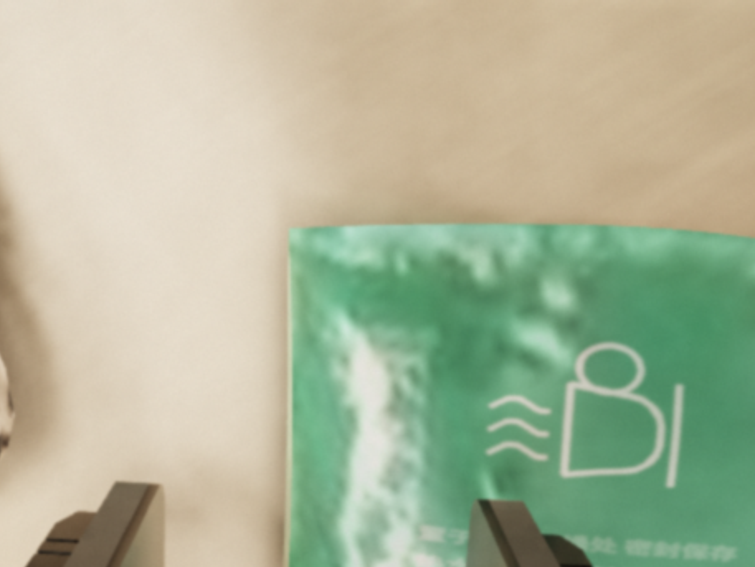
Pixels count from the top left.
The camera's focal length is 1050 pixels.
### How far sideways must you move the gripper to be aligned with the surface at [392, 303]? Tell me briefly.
12 millimeters to the right, roughly.

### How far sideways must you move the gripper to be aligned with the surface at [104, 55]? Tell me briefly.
33 millimeters to the left, roughly.

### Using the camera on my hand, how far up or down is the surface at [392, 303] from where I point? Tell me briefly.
A correction of 35 millimeters up.

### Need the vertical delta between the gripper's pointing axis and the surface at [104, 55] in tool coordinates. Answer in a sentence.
Moving 72 millimeters up aligns it.

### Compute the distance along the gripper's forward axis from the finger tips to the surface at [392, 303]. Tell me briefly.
22 millimeters or so.

